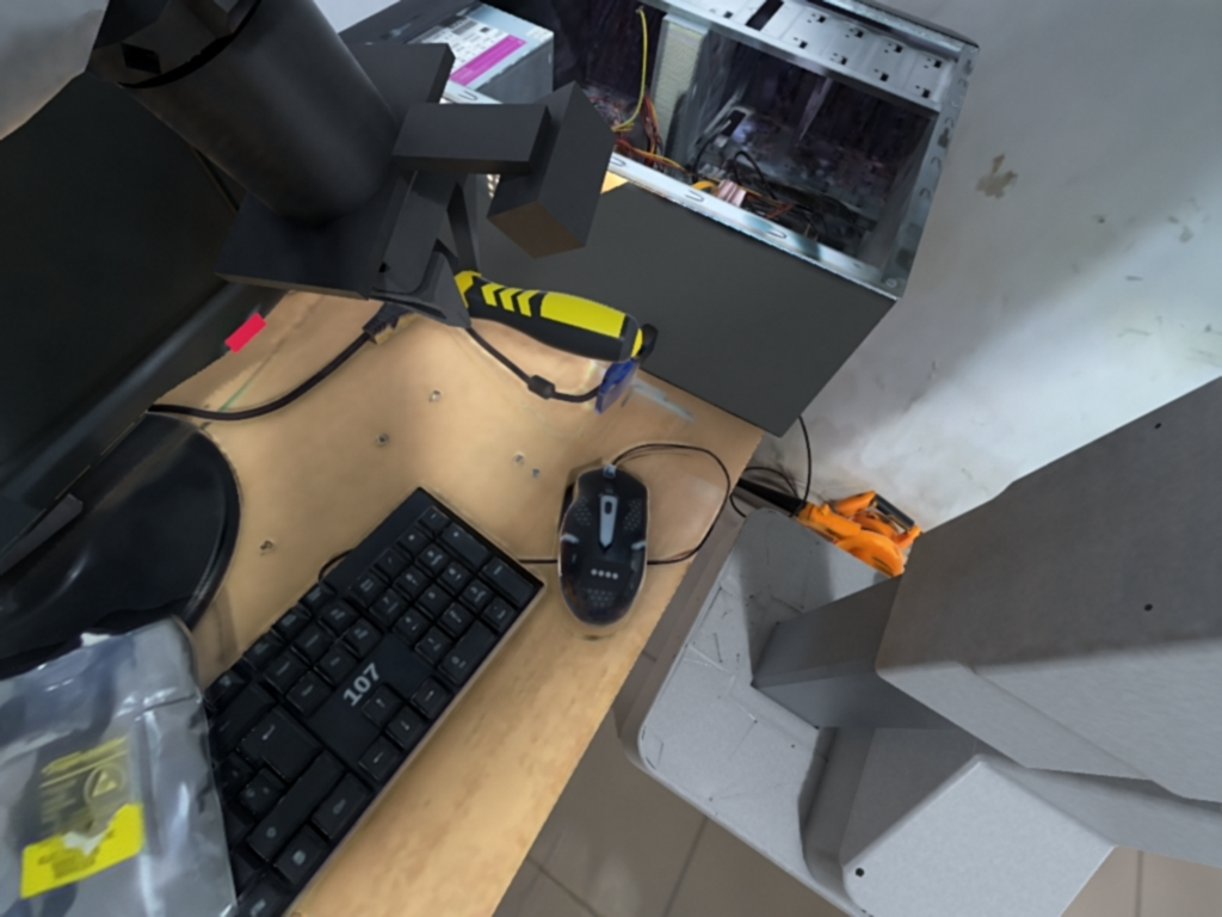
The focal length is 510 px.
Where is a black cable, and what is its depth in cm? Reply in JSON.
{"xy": [542, 386], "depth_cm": 39.1}
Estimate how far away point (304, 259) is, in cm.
17.8
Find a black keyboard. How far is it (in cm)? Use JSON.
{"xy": [338, 687], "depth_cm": 30.4}
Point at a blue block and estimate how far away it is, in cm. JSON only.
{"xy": [611, 381], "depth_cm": 38.0}
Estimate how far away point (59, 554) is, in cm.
31.9
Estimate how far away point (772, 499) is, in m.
1.161
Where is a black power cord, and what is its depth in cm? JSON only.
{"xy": [388, 320], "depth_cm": 43.3}
